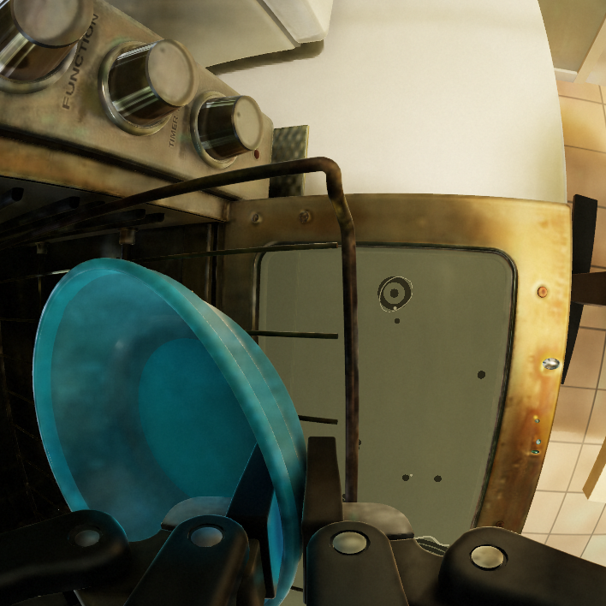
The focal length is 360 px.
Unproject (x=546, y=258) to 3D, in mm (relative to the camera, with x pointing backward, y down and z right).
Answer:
(-141, -22, 115)

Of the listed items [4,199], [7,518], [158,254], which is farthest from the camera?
[7,518]

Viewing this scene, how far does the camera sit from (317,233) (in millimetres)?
185

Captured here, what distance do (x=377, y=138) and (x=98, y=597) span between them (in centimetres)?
27.1

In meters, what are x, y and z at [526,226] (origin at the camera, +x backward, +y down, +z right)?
(-0.144, -0.038, 0.106)

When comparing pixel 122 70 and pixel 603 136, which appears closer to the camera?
pixel 122 70

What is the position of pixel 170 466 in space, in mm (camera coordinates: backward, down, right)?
(-127, 65, -55)

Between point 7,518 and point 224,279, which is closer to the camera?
point 224,279

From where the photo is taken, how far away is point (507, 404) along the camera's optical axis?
0.490 feet

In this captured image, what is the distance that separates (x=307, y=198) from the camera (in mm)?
186

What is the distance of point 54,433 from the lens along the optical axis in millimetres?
113

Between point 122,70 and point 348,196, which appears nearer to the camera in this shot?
point 122,70

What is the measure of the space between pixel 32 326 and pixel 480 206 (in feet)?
1.410

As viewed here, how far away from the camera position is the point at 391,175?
0.232 metres

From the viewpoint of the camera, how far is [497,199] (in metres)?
0.149

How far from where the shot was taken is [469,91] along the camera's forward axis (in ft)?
0.672

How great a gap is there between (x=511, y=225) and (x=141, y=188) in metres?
0.171

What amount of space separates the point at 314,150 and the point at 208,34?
130 mm

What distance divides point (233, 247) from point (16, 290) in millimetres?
291

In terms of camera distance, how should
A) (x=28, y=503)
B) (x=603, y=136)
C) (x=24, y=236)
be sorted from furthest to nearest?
(x=603, y=136)
(x=28, y=503)
(x=24, y=236)

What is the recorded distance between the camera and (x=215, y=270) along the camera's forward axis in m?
0.208

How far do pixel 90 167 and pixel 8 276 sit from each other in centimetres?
29.5

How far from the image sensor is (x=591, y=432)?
0.878m
